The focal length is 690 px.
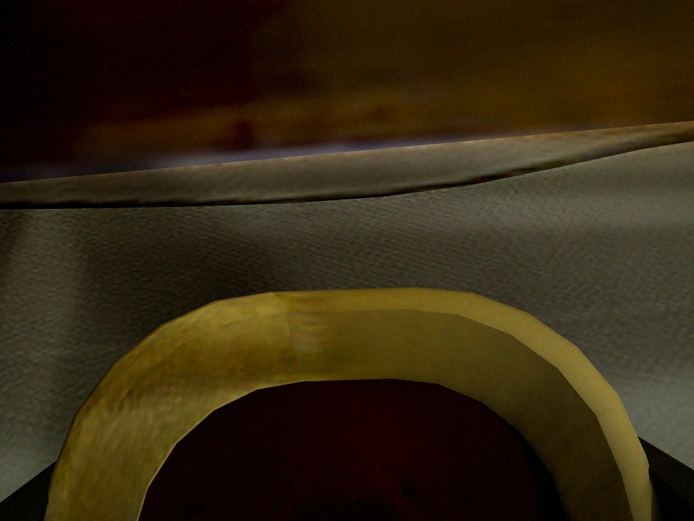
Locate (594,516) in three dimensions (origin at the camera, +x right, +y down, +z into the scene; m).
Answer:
(0.034, 0.035, 0.093)

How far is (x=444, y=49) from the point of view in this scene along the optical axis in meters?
0.218

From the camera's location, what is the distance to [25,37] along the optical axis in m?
0.199

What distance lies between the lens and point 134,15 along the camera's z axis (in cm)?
19.7

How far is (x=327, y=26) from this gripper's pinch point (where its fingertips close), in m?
0.142

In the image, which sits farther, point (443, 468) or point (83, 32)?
point (83, 32)

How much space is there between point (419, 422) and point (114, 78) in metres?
0.156

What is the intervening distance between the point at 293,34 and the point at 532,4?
73 mm

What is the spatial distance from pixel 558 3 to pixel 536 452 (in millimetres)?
153

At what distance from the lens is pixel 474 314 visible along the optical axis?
0.329 ft

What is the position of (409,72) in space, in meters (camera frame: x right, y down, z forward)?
(0.020, -0.061, 0.223)

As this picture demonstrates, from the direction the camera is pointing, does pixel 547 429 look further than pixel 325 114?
No

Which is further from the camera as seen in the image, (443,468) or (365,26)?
(365,26)

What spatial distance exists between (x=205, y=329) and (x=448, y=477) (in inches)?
1.70

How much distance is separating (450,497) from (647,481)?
2.9cm

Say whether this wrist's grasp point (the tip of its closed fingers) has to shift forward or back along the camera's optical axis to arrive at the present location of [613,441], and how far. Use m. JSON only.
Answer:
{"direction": "back", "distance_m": 0.020}

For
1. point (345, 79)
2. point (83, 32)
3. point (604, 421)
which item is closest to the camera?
point (604, 421)

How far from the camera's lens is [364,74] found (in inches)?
8.74

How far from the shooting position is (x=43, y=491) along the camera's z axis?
0.285ft

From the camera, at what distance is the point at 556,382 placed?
9.7 cm

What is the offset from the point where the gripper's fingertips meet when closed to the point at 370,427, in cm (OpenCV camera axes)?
(0.4, -0.5, 0.2)

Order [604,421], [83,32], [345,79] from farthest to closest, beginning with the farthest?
[345,79] > [83,32] > [604,421]

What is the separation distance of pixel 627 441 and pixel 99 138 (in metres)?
0.197

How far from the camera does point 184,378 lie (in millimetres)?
103

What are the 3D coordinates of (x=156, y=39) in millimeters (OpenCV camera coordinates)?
(-56, -66, 204)

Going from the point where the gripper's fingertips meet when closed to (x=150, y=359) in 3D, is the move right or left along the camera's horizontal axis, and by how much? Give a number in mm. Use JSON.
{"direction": "left", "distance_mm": 28}

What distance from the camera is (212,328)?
0.100m
